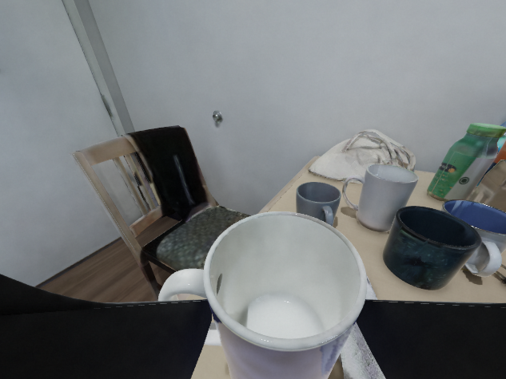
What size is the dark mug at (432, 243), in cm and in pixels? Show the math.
Physical span ≈ 13.1 cm
Endpoints: (415, 286), (445, 212)
Span in pixels = √((445 − 415)² + (286 − 212)²) = 80 px
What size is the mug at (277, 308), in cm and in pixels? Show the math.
Physical span ≈ 8.0 cm
Endpoints: (224, 354), (353, 246)
Span in pixels = √((353 − 224)² + (354 − 246)²) = 168 px
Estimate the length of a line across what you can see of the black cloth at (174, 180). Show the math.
Physical span ≈ 43.6 cm
Endpoints: (151, 129), (191, 216)
Span in pixels = √((191 − 151)² + (216 − 129)²) = 96 px
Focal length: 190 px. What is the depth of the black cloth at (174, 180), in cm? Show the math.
Depth = focal length × physical span ÷ span in pixels = 190 × 43.6 ÷ 96 = 86.3 cm
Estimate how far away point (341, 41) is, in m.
0.635
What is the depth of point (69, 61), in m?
1.055
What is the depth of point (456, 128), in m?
0.598
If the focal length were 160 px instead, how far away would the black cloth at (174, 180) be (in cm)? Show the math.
Depth = focal length × physical span ÷ span in pixels = 160 × 43.6 ÷ 96 = 72.7 cm
